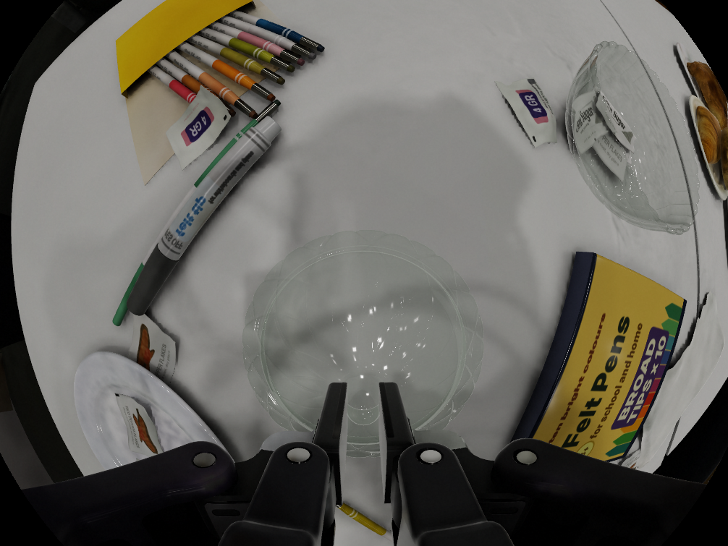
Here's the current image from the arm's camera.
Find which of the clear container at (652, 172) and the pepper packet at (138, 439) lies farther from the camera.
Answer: The pepper packet
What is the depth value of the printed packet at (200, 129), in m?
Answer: 0.129 m
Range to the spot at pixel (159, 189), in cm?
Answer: 13.5 cm
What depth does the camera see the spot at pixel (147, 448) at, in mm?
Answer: 141 mm
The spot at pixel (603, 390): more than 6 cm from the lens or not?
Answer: Yes
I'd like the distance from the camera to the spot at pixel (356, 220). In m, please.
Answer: 0.138 m
